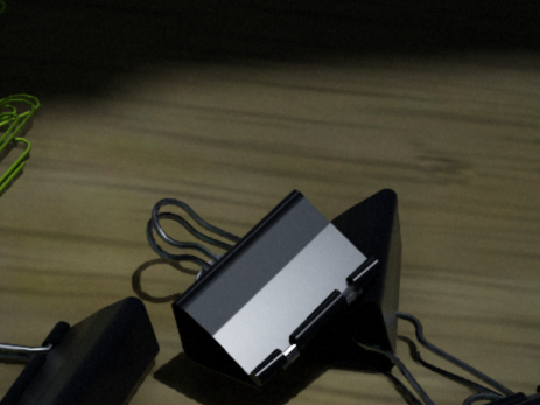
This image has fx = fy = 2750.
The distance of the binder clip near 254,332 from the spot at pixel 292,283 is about 1.3 centimetres.
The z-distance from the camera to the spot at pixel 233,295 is 53.3 centimetres.
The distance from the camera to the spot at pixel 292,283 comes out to 53.6 centimetres.
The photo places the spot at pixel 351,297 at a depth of 53.7 centimetres.
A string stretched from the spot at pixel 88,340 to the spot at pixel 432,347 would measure 6.8 centimetres.
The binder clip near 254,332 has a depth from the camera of 53.0 centimetres.
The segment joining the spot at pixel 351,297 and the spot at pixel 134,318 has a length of 4.3 centimetres.
